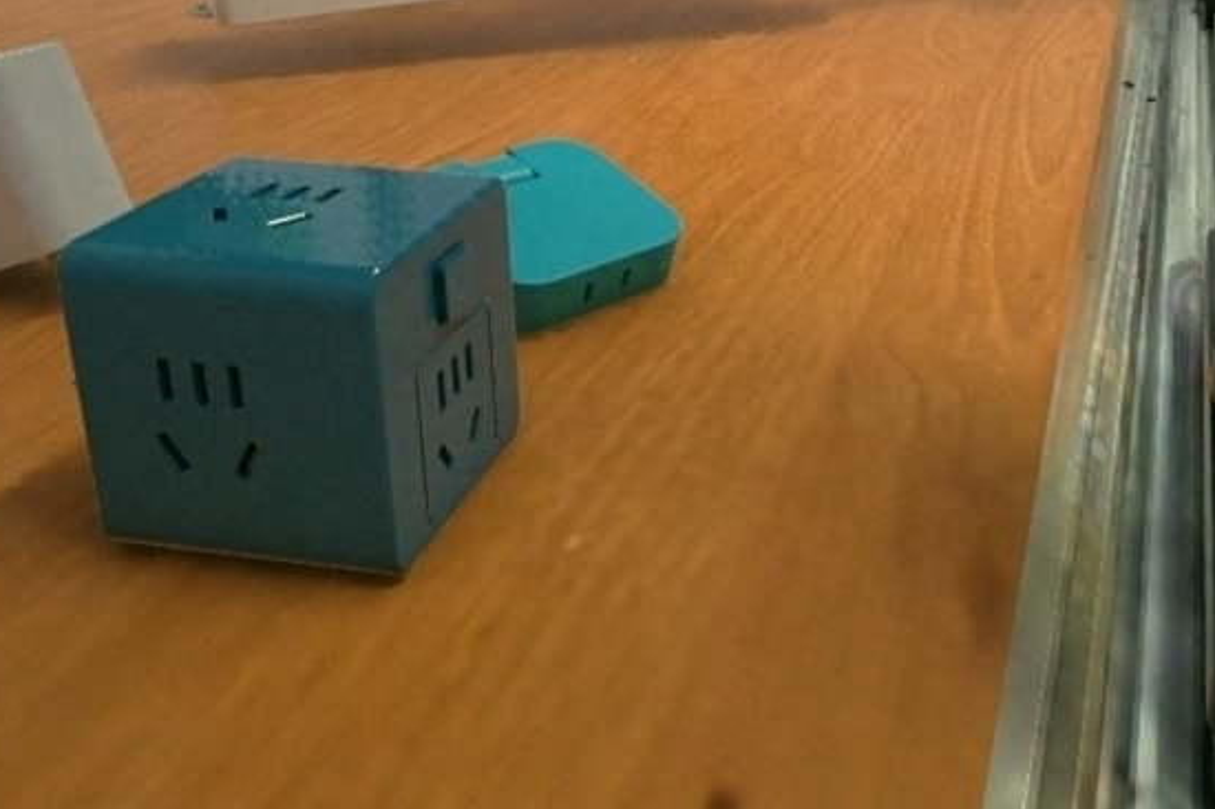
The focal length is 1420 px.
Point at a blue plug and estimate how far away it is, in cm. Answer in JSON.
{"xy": [246, 332], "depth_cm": 24.2}
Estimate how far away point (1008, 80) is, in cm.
62.2
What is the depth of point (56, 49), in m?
0.366
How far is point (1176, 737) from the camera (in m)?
0.220
